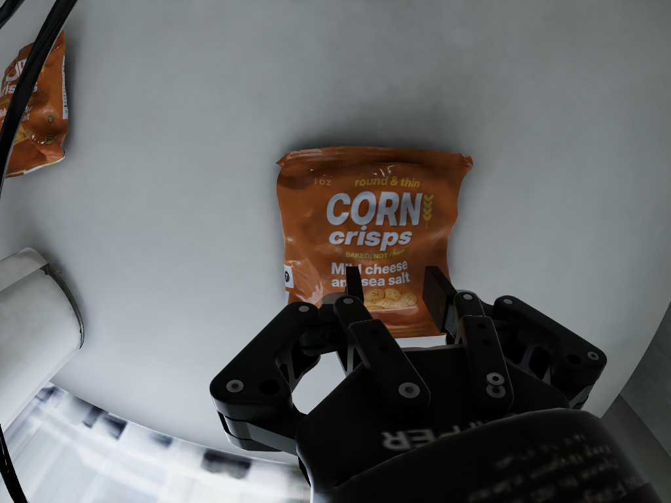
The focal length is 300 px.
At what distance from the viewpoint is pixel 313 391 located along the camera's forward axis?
294 mm

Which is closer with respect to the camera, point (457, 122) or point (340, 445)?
point (340, 445)

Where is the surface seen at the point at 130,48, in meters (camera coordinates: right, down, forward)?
(-0.177, -0.175, 0.178)

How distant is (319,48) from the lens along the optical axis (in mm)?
188

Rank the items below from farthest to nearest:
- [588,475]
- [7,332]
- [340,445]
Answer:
[7,332], [340,445], [588,475]

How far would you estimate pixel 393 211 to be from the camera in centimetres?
19.3

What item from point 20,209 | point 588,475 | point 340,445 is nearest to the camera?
point 588,475

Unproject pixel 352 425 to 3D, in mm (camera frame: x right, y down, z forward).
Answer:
(4, 44, 68)

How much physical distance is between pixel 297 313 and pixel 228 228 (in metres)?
0.145

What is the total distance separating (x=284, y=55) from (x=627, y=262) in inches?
16.77

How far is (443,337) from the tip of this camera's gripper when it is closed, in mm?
140

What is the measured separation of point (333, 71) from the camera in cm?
19.4

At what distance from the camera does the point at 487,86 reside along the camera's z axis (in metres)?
0.194

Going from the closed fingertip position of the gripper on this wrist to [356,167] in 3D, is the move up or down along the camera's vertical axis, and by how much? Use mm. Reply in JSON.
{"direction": "up", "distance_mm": 72}

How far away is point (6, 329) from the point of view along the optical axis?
15.7 cm

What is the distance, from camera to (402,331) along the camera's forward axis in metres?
0.235

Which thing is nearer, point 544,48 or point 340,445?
point 340,445

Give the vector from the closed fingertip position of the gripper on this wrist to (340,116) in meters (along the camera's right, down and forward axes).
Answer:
(-0.028, -0.115, 0.034)

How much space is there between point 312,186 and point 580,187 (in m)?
0.251

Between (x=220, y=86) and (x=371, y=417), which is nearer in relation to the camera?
(x=371, y=417)

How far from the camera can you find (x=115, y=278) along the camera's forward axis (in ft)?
0.823

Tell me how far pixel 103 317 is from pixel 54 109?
0.227m

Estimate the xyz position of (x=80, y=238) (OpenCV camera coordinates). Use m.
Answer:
(-0.263, -0.013, 0.236)

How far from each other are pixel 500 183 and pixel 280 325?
0.691ft

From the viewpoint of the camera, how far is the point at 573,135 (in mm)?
203

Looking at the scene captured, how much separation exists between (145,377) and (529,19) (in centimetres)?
54.9

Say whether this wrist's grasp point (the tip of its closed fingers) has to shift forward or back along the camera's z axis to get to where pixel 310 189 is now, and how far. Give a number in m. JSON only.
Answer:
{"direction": "forward", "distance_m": 0.027}
